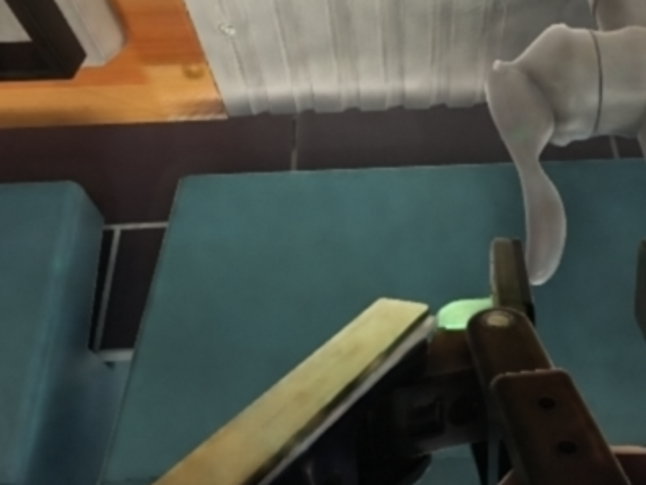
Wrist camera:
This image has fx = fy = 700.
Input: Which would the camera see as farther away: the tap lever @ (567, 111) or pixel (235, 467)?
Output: the tap lever @ (567, 111)
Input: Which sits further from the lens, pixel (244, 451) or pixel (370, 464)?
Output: pixel (370, 464)
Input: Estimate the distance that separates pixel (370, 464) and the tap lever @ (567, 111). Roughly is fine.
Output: around 12 cm
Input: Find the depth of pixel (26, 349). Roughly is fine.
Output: around 22 cm
